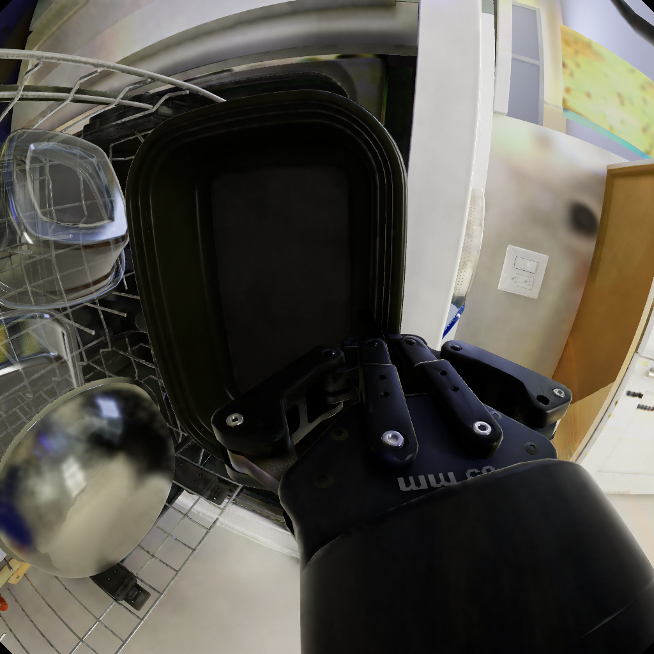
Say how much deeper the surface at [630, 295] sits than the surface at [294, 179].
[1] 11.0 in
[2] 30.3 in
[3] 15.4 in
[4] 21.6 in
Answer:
1
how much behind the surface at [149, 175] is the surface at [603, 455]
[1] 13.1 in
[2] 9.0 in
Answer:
1
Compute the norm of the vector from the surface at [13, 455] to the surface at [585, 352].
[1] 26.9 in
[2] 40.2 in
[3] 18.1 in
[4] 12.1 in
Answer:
2
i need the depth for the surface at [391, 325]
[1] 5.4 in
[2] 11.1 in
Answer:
1
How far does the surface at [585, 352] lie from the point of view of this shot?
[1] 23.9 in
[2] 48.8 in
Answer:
1
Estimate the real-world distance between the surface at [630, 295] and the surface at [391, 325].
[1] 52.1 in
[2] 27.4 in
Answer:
2
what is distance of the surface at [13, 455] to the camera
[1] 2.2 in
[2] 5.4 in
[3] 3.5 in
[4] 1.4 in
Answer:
2
